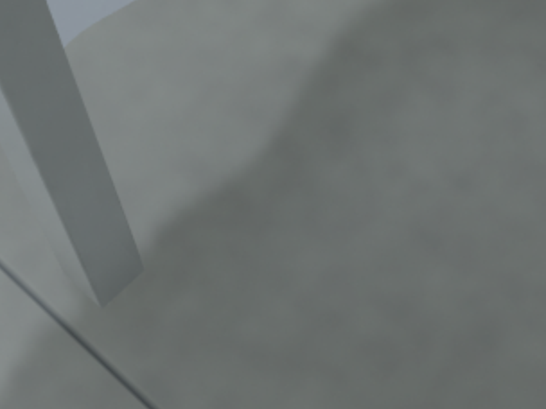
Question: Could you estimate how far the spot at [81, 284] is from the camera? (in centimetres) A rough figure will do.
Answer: 99

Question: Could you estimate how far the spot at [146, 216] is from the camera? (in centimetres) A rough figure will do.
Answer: 103

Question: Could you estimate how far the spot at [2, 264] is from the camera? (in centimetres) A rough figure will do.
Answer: 103

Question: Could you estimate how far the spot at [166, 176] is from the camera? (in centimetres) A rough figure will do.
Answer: 105

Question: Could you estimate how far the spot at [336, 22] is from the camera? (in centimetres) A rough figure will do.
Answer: 109

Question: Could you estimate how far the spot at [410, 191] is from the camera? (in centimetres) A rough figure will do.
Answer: 103

